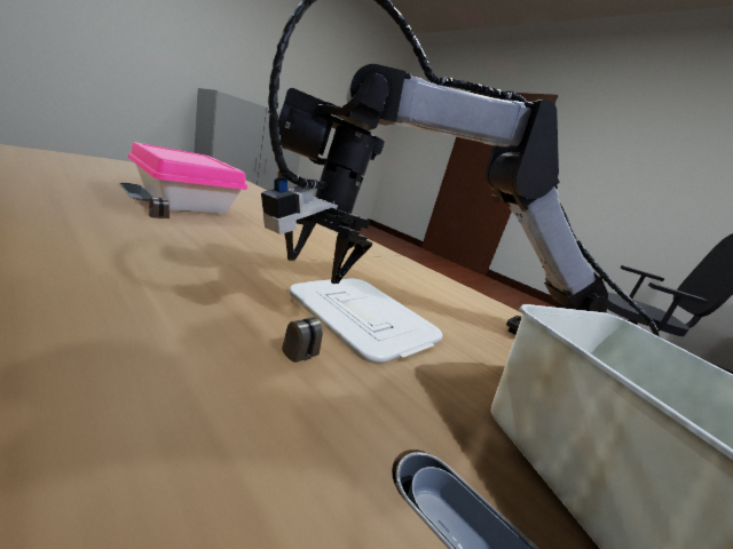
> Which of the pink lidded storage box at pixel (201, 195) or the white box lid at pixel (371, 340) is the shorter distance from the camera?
The white box lid.
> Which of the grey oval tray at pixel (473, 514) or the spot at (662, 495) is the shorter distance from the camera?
The spot at (662, 495).
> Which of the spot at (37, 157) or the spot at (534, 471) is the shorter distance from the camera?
The spot at (534, 471).
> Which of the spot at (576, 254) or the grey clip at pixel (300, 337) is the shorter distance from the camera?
The grey clip at pixel (300, 337).
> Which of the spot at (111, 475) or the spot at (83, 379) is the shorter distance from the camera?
The spot at (111, 475).
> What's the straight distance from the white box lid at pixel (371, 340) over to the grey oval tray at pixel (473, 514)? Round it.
24 cm.
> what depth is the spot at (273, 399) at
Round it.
33 cm.
